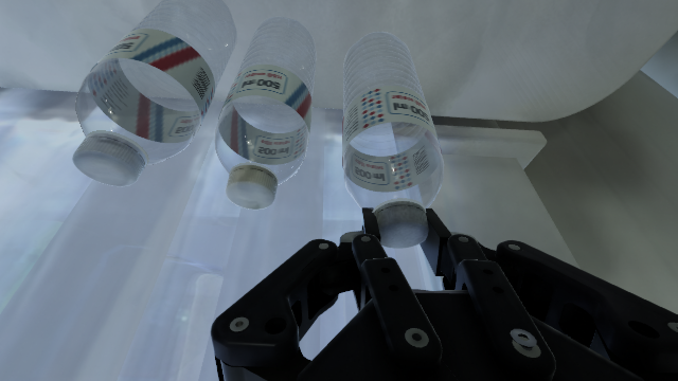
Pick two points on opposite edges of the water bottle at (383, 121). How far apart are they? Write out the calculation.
Actual size ≈ 6.0 cm
Endpoints: (342, 121), (431, 121)
Size in pixels = 431 − 342 = 89 px
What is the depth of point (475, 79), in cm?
32.2
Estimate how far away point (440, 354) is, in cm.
6.4
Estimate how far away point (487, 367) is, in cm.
6.6
